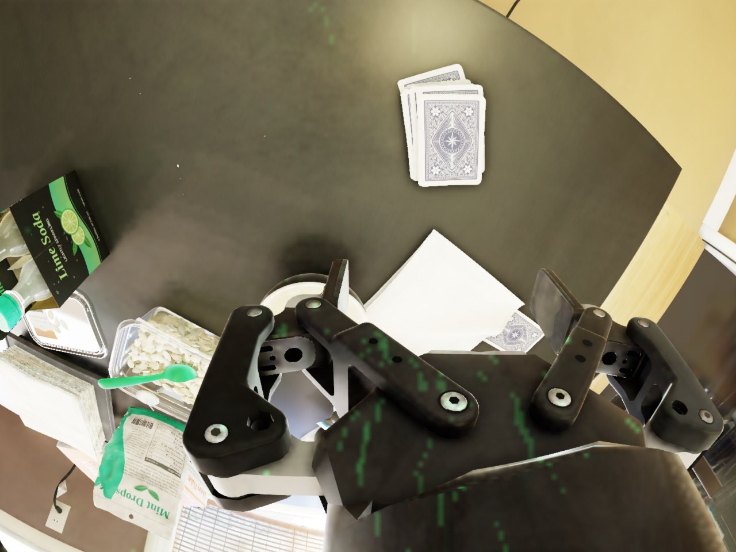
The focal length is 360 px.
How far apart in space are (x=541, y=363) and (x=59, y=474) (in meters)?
1.547

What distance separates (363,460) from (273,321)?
2.29 inches

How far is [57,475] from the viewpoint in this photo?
80.8cm

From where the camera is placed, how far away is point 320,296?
0.420 feet

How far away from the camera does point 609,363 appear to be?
10.8 cm

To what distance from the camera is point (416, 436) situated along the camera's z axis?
70 mm

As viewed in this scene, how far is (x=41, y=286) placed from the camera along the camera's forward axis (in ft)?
0.798

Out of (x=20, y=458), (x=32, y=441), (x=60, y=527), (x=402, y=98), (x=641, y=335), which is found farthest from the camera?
(x=32, y=441)

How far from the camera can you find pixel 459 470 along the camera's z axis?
6.2 cm

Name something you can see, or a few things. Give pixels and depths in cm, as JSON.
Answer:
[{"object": "green spoon", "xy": [176, 370], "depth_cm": 39.7}, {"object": "white green pouch", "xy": [138, 476], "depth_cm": 39.0}, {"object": "black tray", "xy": [35, 348], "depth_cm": 36.7}]

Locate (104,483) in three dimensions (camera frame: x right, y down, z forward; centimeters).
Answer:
(-37.7, 29.7, 35.3)

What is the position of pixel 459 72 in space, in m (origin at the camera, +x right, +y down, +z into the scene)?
(0.084, -0.189, 0.287)

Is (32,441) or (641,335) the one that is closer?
(641,335)

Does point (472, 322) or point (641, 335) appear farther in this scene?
point (472, 322)

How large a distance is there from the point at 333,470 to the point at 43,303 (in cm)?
38.8

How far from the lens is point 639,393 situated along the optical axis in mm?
94

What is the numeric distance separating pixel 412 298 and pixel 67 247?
1.273 ft

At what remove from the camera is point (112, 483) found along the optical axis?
0.357m
